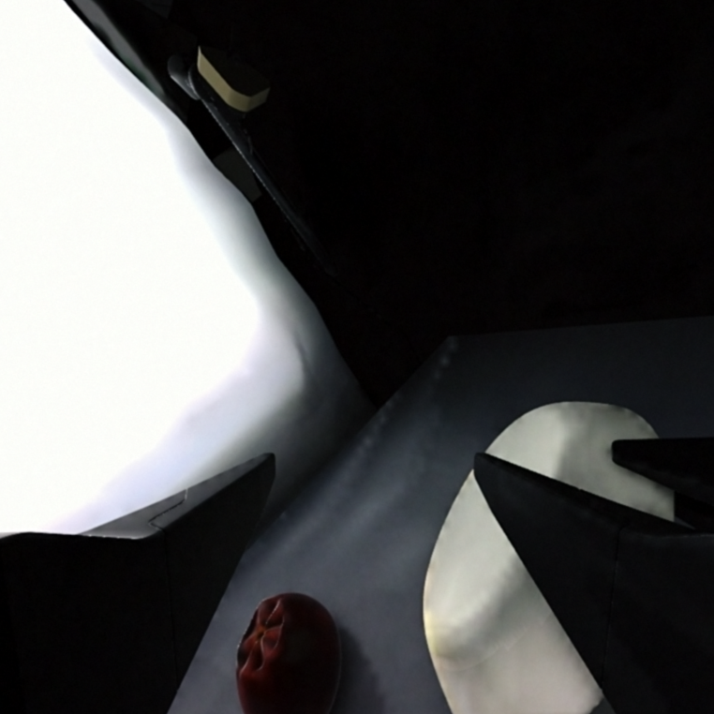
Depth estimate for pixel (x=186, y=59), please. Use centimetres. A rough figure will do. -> It's 24 centimetres away.
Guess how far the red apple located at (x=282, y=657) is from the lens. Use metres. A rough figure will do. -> About 0.16 metres from the camera.
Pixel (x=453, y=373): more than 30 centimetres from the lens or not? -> Yep.
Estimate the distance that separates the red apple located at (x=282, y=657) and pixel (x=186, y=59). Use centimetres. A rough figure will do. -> They're about 52 centimetres apart.
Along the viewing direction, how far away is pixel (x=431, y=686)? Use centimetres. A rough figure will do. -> About 17 centimetres.
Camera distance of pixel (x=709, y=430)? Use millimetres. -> 224 millimetres, roughly.
